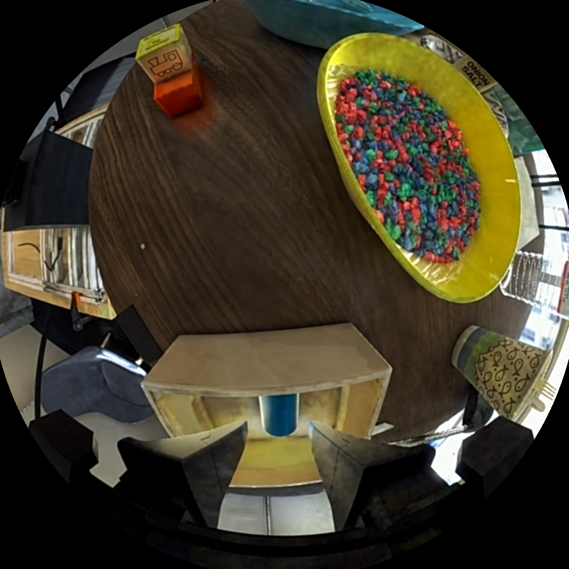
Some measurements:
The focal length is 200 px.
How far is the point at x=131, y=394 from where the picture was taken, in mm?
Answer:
It's about 912 mm away.
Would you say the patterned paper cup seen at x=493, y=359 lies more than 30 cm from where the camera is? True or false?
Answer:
False
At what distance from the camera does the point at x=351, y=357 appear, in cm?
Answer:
Its depth is about 10.1 cm.
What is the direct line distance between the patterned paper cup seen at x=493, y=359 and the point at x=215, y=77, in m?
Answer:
Best guess: 0.352 m.
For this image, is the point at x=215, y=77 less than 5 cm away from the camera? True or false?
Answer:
False
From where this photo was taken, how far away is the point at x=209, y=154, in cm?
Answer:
Somewhere near 11.3 cm.
